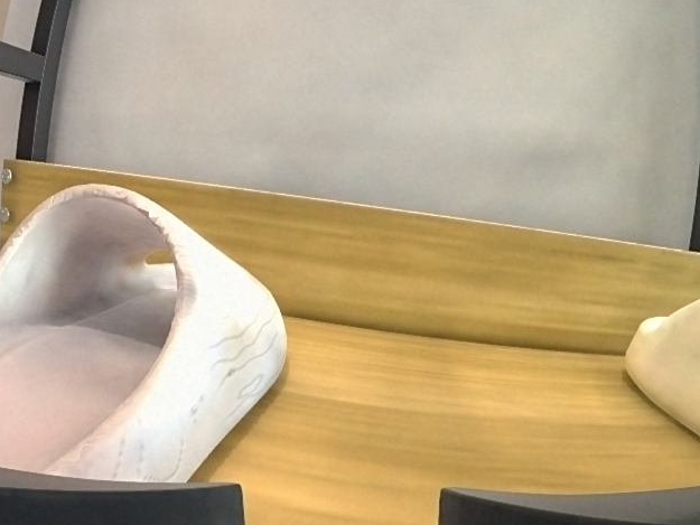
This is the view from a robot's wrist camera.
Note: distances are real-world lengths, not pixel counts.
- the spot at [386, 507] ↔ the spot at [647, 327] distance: 0.203 m
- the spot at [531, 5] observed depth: 0.322 m
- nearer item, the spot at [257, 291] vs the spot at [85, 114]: the spot at [257, 291]
